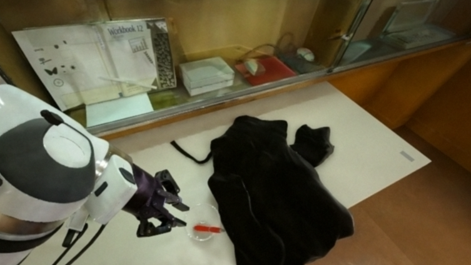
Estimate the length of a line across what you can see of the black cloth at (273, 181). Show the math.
Actual span ≈ 57.2 cm
Endpoints: (240, 116), (313, 261)
Span in pixels = √((313 - 240)² + (261 - 116)²) = 162 px
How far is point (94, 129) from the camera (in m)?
0.64
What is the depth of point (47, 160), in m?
0.17
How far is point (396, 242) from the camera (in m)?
1.35
